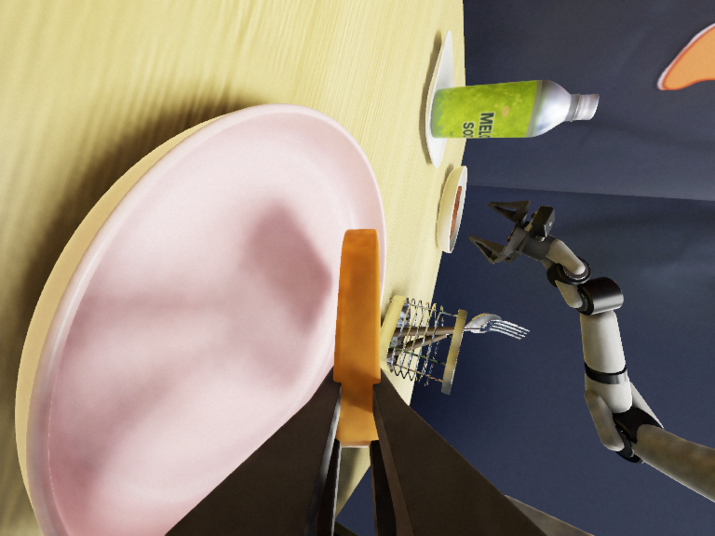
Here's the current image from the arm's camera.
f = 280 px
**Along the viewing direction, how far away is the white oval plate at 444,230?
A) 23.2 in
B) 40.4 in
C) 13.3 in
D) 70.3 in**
A)

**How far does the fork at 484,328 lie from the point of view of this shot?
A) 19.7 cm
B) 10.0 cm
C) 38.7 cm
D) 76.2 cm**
C)

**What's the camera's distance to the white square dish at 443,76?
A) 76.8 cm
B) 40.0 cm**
B)

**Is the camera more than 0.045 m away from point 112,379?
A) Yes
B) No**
A)

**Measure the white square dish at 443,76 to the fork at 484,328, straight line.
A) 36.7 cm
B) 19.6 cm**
A)

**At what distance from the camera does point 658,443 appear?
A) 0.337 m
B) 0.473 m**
B)

